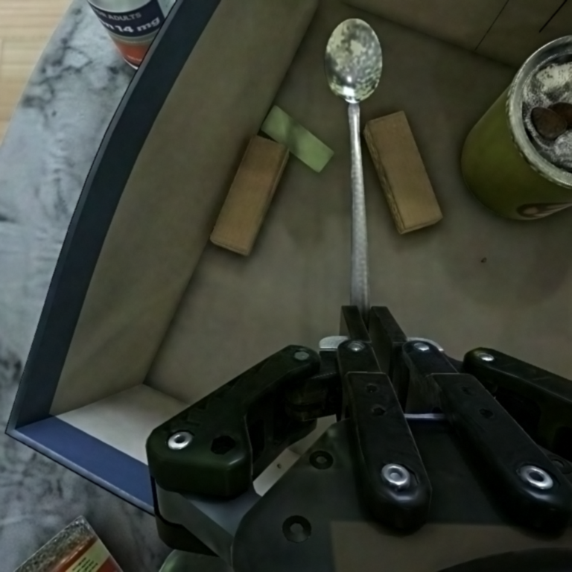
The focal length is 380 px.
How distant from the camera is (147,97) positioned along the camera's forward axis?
0.503 feet

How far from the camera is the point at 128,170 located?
0.158 metres

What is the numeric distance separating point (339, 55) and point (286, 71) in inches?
3.22

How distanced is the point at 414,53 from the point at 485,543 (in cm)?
29.5

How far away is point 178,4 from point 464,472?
18.4 cm

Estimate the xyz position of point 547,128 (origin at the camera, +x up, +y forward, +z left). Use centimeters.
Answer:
(8.5, 20.4, -14.2)

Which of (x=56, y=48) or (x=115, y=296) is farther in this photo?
(x=56, y=48)

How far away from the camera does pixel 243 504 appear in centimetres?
7.7

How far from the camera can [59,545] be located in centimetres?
20.4

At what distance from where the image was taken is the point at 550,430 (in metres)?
0.103

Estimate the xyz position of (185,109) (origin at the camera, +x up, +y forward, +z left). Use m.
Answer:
(0.084, 0.178, 0.048)

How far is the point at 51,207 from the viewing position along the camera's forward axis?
26.3cm

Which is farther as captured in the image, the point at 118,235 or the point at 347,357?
the point at 118,235

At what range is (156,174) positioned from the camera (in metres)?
0.177

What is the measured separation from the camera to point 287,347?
4.84 inches

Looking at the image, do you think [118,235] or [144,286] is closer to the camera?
[118,235]

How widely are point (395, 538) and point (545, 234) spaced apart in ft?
0.830
